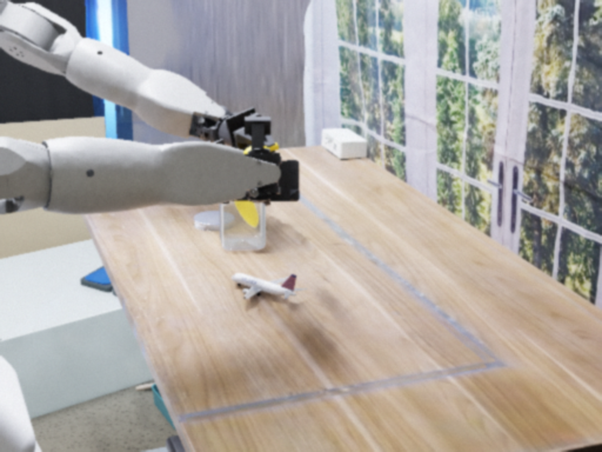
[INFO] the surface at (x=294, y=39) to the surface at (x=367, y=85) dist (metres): 1.4
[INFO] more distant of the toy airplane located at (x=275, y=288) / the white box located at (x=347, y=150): white box
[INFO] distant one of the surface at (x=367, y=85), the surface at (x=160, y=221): surface at (x=367, y=85)
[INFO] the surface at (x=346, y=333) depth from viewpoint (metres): 1.6
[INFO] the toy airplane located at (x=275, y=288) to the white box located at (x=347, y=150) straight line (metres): 0.9
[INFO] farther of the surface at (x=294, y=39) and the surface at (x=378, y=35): surface at (x=294, y=39)
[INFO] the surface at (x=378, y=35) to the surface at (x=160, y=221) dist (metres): 0.7
